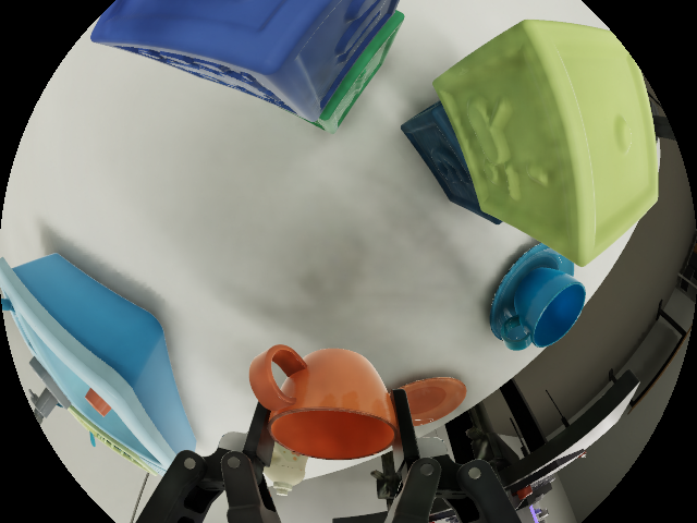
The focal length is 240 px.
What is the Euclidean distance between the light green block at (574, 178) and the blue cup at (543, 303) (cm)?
13 centimetres.
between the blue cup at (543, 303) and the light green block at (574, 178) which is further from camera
The blue cup.
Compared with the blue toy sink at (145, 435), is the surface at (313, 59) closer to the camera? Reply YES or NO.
YES.
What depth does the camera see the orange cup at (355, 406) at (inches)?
3 inches.
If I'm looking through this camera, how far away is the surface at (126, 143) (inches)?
4 inches.
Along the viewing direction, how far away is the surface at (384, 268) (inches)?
6 inches.
